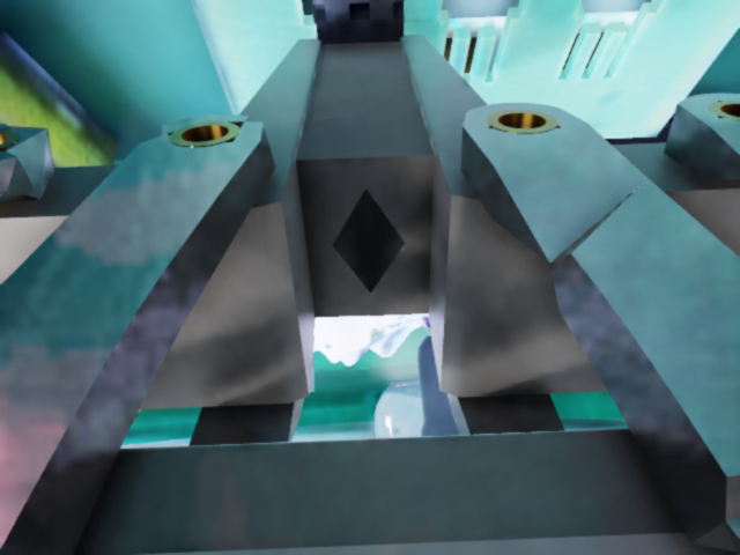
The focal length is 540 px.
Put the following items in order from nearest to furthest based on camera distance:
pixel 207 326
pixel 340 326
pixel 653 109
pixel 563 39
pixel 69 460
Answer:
pixel 69 460, pixel 207 326, pixel 563 39, pixel 653 109, pixel 340 326

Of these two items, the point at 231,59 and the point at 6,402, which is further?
the point at 231,59

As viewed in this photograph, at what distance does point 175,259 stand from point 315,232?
31mm

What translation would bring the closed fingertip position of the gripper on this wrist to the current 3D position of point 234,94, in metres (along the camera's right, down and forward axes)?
(-0.031, -0.010, 0.024)

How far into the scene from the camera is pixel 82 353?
2.4cm

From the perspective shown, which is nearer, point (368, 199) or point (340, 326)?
point (368, 199)

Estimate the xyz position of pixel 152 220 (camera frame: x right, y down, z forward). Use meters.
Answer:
(-0.014, -0.004, 0.034)

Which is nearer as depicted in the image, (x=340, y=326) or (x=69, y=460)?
(x=69, y=460)

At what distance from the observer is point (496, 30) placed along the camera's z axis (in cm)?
11.9

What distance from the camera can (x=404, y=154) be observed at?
57 millimetres

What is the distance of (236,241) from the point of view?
47 mm

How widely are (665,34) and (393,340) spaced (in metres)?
0.230

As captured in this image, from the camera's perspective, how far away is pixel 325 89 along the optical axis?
77 mm

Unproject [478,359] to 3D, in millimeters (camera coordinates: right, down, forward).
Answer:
(11, 8, 55)

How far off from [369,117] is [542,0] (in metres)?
0.065

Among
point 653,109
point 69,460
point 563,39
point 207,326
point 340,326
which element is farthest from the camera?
point 340,326

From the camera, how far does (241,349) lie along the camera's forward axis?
0.177ft

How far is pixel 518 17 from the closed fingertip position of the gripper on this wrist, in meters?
0.038

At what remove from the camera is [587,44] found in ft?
0.393

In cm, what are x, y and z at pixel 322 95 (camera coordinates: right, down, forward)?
(-0.7, -2.5, 7.5)

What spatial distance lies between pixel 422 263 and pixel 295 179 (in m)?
0.018

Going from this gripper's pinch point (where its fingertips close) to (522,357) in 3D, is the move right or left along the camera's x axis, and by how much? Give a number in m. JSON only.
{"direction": "right", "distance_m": 0.017}

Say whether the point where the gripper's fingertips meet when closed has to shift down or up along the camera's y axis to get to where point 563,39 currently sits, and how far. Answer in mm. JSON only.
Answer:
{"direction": "up", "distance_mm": 18}

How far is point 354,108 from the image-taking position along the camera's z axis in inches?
2.75

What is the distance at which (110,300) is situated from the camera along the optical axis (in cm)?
2.7
